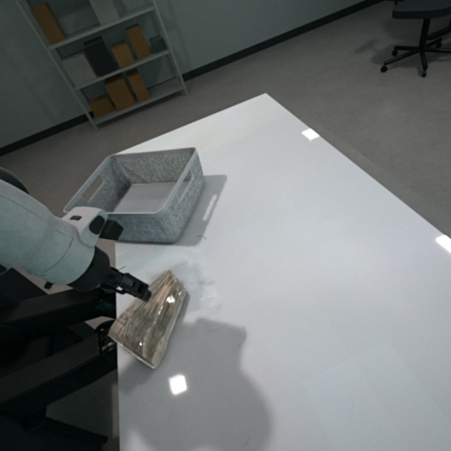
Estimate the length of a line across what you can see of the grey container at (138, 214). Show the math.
True size ≈ 41.0 cm
Edges: (66, 205), (200, 192)
Apparent size = √((200 − 66)² + (205 − 192)²) = 135 px
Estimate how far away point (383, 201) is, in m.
0.74
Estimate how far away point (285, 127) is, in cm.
111.5
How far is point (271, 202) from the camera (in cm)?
85.1
